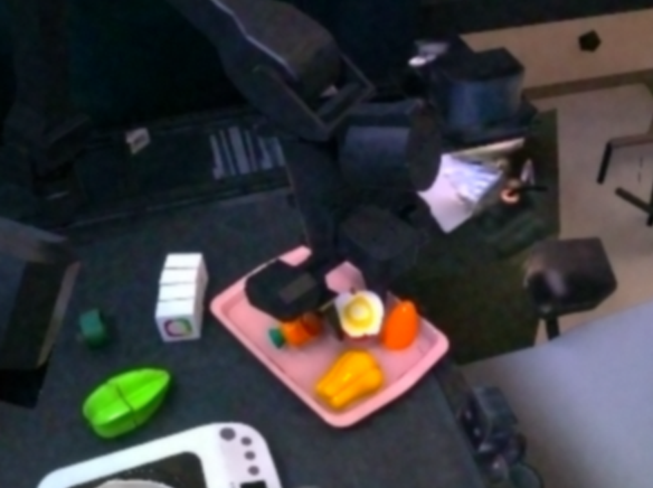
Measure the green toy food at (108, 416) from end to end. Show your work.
Physical span ≈ 4.7 cm
Edges: (98, 386), (114, 435)
Apparent span = √((114 - 98)² + (435 - 386)²) = 52 px
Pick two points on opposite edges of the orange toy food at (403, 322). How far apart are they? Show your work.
Physical span ≈ 4.9 cm
Edges: (390, 348), (413, 303)
Apparent span = √((413 - 390)² + (348 - 303)²) = 51 px
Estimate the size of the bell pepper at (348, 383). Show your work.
Physical span ≈ 5.6 cm
Edges: (330, 402), (373, 359)
Apparent span = √((373 - 330)² + (402 - 359)²) = 61 px
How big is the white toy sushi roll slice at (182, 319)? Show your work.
Physical span ≈ 4.1 cm
Edges: (157, 322), (200, 318)
Apparent span = √((200 - 157)² + (322 - 318)²) = 43 px
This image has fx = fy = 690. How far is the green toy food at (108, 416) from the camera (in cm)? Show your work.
Depth = focal length × physical span / apparent span = 690 × 4.7 / 52 = 62.4 cm
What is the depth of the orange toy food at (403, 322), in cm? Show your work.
Depth = focal length × physical span / apparent span = 690 × 4.9 / 51 = 66.3 cm
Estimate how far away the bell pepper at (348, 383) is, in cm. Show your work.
Depth = focal length × physical span / apparent span = 690 × 5.6 / 61 = 63.3 cm
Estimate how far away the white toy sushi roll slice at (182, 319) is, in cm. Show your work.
Depth = focal length × physical span / apparent span = 690 × 4.1 / 43 = 65.8 cm
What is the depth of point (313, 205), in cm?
57.4
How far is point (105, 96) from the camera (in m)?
1.011
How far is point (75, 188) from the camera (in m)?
0.810
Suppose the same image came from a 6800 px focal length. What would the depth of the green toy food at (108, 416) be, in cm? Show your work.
Depth = focal length × physical span / apparent span = 6800 × 4.7 / 52 = 614.6 cm
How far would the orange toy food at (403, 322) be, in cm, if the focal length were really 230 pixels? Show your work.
Depth = focal length × physical span / apparent span = 230 × 4.9 / 51 = 22.1 cm
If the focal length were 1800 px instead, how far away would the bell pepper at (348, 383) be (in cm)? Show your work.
Depth = focal length × physical span / apparent span = 1800 × 5.6 / 61 = 165.2 cm
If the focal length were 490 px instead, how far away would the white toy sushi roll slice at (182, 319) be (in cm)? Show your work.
Depth = focal length × physical span / apparent span = 490 × 4.1 / 43 = 46.7 cm
